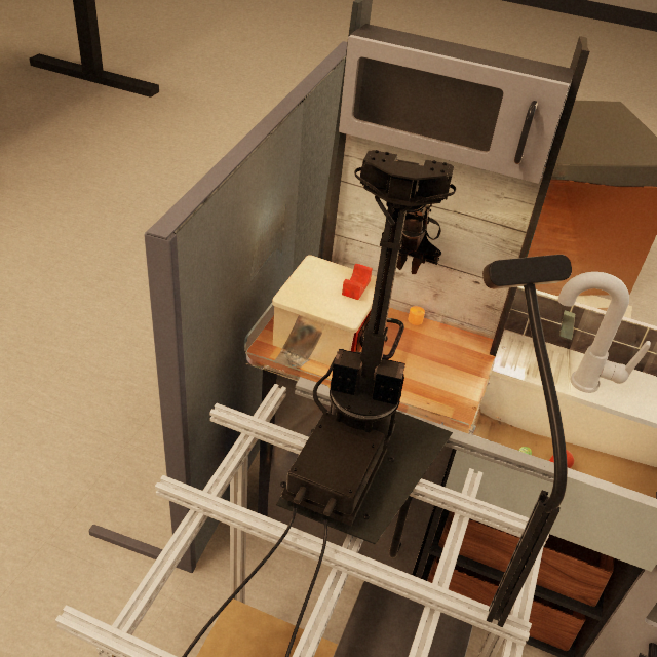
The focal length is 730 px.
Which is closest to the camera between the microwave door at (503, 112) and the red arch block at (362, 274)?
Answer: microwave door
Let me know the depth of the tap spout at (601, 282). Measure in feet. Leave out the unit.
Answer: 3.6
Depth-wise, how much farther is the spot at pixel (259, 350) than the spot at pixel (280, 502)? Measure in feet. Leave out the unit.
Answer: 1.0
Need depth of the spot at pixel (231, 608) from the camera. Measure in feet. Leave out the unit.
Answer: 4.1
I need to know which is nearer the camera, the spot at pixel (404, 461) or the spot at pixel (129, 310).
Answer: spot at pixel (404, 461)
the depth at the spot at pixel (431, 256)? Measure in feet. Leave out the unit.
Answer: 3.9
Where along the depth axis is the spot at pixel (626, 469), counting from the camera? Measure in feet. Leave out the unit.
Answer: 4.1
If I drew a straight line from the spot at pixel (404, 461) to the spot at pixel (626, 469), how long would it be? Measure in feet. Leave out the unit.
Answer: 1.5
